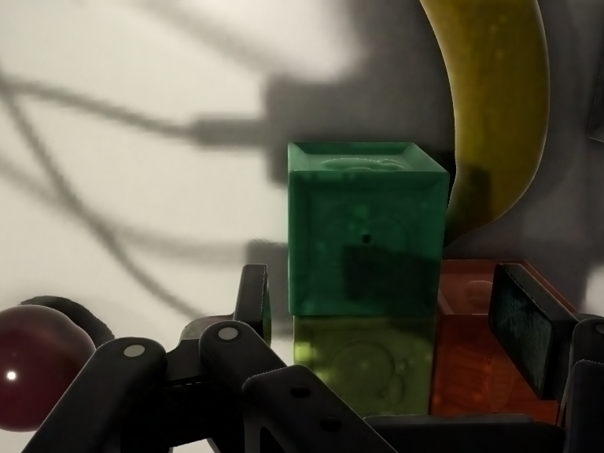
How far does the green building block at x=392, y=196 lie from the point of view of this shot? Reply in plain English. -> 18.8 centimeters.
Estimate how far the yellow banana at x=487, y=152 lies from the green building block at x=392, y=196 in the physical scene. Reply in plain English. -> Just about 4.5 centimeters.
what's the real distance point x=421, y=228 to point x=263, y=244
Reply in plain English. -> 8.1 centimeters
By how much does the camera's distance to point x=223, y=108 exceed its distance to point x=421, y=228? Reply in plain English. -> Around 3.4 centimeters deeper.
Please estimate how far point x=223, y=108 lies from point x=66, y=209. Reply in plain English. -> About 8.3 centimeters apart.
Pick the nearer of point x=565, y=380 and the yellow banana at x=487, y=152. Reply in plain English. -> Point x=565, y=380 is closer to the camera.
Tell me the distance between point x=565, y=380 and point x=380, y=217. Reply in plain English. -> Roughly 8.2 centimeters in a straight line.
